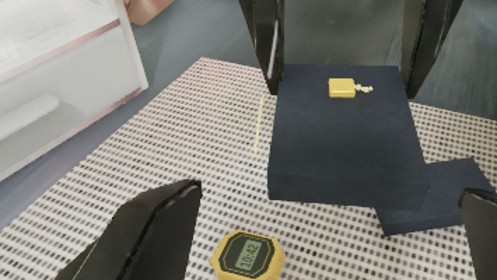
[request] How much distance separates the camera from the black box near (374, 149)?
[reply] 5.0 inches
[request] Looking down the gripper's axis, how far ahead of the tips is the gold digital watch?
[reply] 3.1 inches
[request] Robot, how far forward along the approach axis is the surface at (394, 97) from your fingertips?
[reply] 1.9 inches
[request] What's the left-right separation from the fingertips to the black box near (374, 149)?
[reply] right: 0.5 inches
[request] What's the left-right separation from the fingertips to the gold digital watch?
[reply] left: 1.1 inches
